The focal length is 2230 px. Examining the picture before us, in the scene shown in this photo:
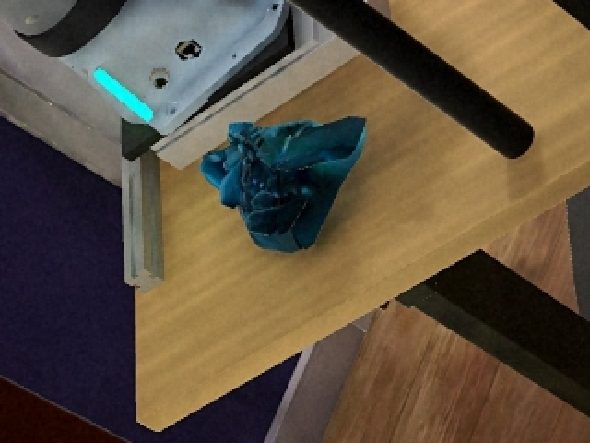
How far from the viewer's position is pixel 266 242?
185.9 centimetres

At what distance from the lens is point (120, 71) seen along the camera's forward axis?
6.374 ft

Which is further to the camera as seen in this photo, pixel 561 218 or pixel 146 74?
pixel 561 218

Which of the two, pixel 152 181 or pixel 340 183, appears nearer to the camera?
pixel 340 183

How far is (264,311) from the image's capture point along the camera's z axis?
1.845 meters

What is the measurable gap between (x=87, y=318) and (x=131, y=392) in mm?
121

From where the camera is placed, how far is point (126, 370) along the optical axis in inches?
111.08

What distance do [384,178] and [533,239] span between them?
3.665 feet

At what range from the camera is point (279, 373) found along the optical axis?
298.2 centimetres

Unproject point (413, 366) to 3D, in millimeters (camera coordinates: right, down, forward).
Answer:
(158, 192, 2955)

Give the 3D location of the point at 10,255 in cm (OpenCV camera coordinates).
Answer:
(-34.5, 4.1, 269.7)

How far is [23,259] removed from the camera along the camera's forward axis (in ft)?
8.889

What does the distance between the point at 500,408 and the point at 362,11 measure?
1.306 meters

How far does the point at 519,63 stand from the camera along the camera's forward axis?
5.772 feet

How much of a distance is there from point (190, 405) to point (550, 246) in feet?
3.553

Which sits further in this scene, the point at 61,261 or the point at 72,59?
the point at 61,261

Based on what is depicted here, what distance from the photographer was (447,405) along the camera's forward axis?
287.9cm

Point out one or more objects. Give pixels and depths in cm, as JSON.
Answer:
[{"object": "blue cloth", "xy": [281, 218], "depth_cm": 180.1}]
